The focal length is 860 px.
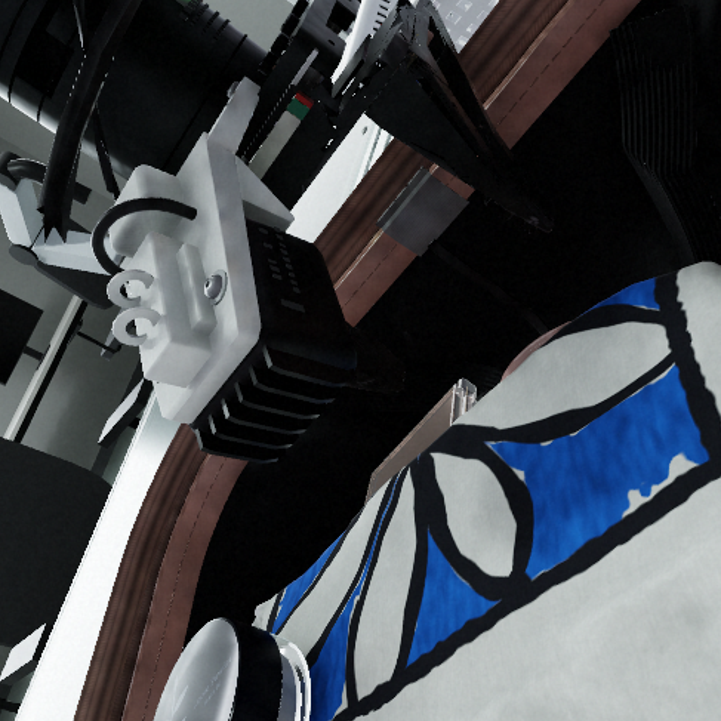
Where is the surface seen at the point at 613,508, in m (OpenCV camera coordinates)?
(0.055, 0.032, 0.184)

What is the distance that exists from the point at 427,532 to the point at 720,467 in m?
0.099

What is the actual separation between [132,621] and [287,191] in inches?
8.84

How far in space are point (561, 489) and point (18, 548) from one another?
198.2 centimetres

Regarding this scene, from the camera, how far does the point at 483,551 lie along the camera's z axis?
219 millimetres

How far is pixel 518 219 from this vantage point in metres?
0.273

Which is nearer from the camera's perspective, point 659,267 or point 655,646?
point 655,646

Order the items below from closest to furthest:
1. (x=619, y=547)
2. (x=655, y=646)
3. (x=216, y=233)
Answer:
(x=655, y=646)
(x=619, y=547)
(x=216, y=233)

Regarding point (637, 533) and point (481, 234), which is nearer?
point (637, 533)

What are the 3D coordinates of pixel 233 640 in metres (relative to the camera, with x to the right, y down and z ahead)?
(-0.039, 0.085, 0.257)

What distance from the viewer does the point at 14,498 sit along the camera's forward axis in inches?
79.24

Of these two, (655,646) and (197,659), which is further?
(197,659)

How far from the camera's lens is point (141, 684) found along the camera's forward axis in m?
0.355

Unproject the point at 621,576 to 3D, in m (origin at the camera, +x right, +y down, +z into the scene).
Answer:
(0.054, 0.045, 0.174)

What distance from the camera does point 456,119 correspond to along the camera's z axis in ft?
0.794

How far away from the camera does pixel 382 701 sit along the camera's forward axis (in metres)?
0.225

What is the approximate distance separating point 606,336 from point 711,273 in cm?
2.9

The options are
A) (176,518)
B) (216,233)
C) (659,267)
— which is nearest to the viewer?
(216,233)

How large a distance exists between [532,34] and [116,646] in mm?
295

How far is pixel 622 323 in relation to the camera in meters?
0.218

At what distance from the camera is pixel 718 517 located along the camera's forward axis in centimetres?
15.9

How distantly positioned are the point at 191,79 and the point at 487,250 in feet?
0.483

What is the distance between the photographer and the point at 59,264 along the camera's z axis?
55.51 inches
